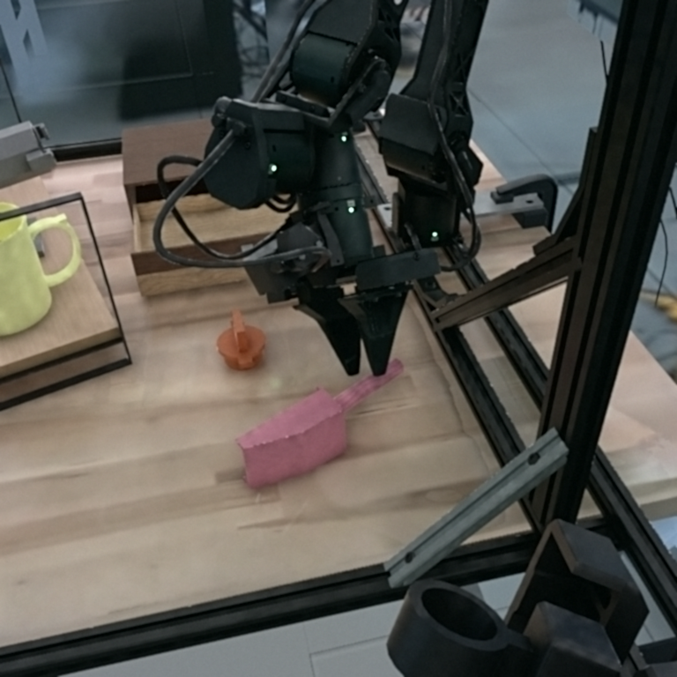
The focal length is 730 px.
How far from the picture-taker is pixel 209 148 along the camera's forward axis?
53.6 centimetres

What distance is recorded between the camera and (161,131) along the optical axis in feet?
3.096

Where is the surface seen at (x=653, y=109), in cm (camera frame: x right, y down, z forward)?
(13.3, -9.7, 30.7)

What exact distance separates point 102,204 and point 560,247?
0.678 m

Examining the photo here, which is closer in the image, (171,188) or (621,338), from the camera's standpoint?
(621,338)

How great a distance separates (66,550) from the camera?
1.744 feet

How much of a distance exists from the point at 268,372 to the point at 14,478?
0.229 m

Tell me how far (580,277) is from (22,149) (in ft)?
1.818

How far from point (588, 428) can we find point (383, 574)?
0.581 feet

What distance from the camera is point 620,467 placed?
0.571 m

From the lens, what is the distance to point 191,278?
76.3cm

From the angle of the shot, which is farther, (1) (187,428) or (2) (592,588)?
(1) (187,428)

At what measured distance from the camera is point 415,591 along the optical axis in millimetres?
216

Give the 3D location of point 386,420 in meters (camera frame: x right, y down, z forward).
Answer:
(0.041, 0.070, 0.618)

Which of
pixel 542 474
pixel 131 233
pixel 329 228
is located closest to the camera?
pixel 542 474

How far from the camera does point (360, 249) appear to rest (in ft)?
1.914

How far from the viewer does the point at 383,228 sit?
842 millimetres
